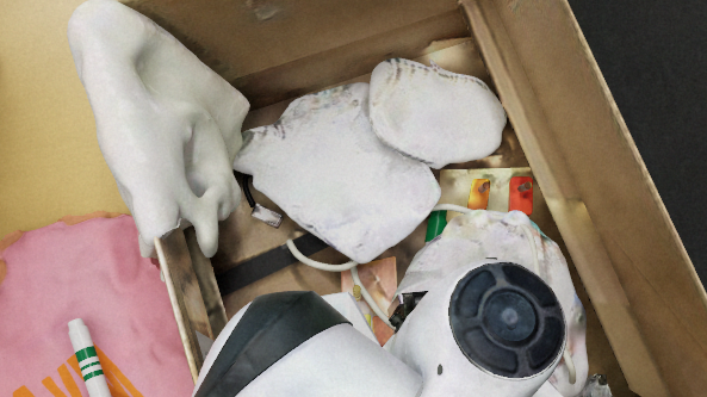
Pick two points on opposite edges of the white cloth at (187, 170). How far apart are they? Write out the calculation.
Physical span: about 19.4 cm
Edge pixels: (141, 14), (213, 256)
Apparent span = sqrt((213 - 141)^2 + (256 - 14)^2) = 252 px
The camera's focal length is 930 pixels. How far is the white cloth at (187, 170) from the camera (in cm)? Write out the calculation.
Distance = focal length * physical span / apparent span = 930 * 19.4 / 252 = 71.6 cm
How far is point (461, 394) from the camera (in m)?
0.500
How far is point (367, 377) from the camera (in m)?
0.519
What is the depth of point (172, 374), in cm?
85.7
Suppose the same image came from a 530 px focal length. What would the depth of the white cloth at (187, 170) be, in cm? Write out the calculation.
Distance = focal length * physical span / apparent span = 530 * 19.4 / 252 = 40.8 cm
